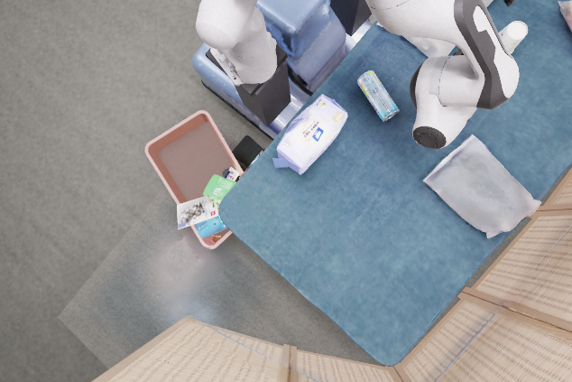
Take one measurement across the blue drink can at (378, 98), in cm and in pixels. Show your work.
Actual size ≈ 15.4 cm
Edge pixels: (363, 74), (391, 117)
Apparent size = √((391 - 363)² + (117 - 74)²) = 51 px
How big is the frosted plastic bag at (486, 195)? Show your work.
Actual size ≈ 25.8 cm
Edge pixels: (446, 155), (515, 224)
Apparent size = √((515 - 446)² + (224 - 155)²) = 98 px
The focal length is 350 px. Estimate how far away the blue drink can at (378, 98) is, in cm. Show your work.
Depth = focal length · actual size / apparent size = 350 · 15.4 / 51 = 105.7 cm
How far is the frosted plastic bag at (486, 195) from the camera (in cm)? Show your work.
Depth = focal length · actual size / apparent size = 350 · 25.8 / 98 = 92.1 cm
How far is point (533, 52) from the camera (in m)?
1.037
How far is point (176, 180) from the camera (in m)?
1.821
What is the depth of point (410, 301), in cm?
103.0
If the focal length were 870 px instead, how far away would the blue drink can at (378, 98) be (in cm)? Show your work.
Depth = focal length · actual size / apparent size = 870 · 15.4 / 51 = 262.7 cm
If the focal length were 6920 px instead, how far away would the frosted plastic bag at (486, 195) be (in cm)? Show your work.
Depth = focal length · actual size / apparent size = 6920 · 25.8 / 98 = 1821.8 cm
